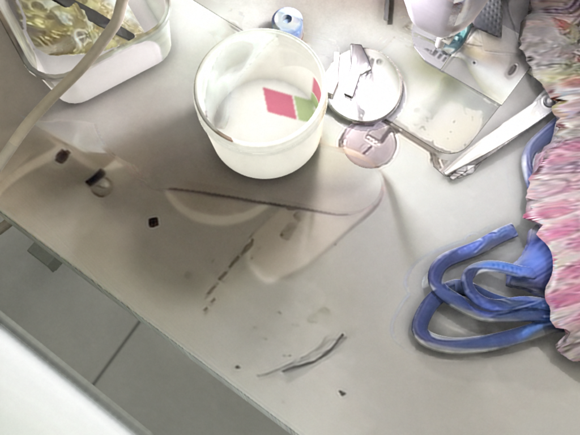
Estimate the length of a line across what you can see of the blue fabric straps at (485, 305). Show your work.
Real size ≈ 8.2 cm
Edges: (469, 243), (496, 349)
Size in pixels = √((496 − 469)² + (349 − 243)²) = 109 px
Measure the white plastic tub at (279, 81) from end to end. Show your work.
Real size ≈ 11.2 cm
Edges: (260, 28), (260, 178)
Size in pixels = 178 − 28 = 150 px
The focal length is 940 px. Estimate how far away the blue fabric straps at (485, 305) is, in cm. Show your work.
Distance from the camera = focal length × real size ÷ size in pixels = 940 × 8.2 ÷ 109 = 70.7 cm
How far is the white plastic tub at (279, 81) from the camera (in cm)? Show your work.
Distance from the camera = focal length × real size ÷ size in pixels = 940 × 11.2 ÷ 150 = 70.2 cm
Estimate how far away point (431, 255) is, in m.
0.702
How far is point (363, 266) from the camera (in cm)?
70.2
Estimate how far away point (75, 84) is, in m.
0.720
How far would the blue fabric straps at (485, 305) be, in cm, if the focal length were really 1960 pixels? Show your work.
Distance from the camera = focal length × real size ÷ size in pixels = 1960 × 8.2 ÷ 109 = 147.4 cm
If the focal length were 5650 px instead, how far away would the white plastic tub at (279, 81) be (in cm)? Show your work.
Distance from the camera = focal length × real size ÷ size in pixels = 5650 × 11.2 ÷ 150 = 421.9 cm
